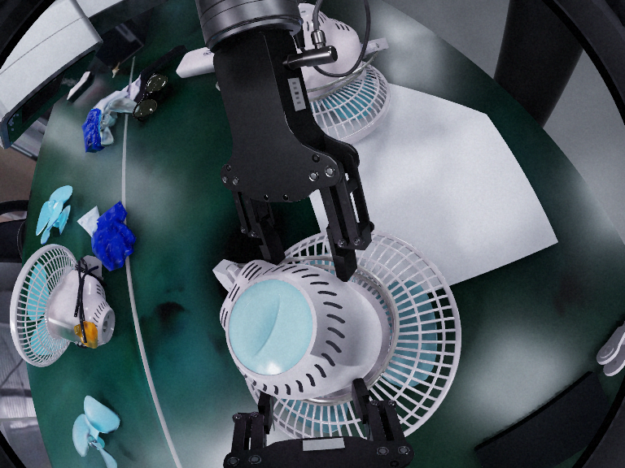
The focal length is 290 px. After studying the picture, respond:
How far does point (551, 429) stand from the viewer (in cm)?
18.8

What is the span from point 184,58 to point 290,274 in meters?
0.596

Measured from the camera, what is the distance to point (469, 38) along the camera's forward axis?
118.5 cm

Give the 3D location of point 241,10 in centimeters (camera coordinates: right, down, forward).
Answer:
(-3.5, -10.9, 11.1)

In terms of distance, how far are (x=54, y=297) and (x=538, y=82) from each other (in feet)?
2.659

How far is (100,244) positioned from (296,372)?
1.639 ft

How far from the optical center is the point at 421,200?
307 millimetres

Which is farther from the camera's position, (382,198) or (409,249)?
(382,198)

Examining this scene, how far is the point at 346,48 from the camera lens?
0.288m

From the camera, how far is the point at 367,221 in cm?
16.7

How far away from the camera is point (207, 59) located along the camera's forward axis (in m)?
0.482

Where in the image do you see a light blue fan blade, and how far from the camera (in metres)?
(50,214), 0.524 metres

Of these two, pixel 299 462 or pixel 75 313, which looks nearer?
pixel 299 462

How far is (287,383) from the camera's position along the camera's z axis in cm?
13.8

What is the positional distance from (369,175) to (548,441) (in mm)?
375

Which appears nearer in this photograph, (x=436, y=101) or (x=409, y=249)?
(x=409, y=249)

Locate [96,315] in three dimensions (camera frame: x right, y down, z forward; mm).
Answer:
(-325, 123, 348)

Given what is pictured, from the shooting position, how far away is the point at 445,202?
0.298m

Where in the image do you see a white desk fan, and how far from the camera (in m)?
(277,313), 0.146 m
